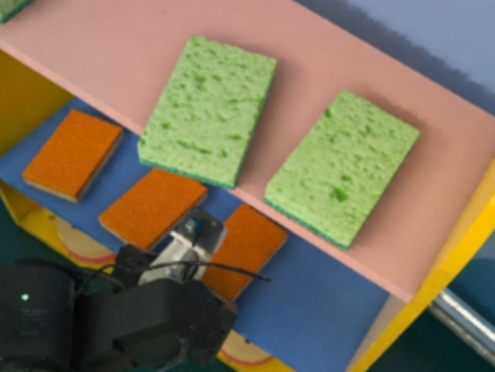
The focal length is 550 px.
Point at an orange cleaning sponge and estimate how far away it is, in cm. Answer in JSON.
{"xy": [85, 144], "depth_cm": 67.6}
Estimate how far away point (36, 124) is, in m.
0.69
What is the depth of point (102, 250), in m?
0.74
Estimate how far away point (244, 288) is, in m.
0.64
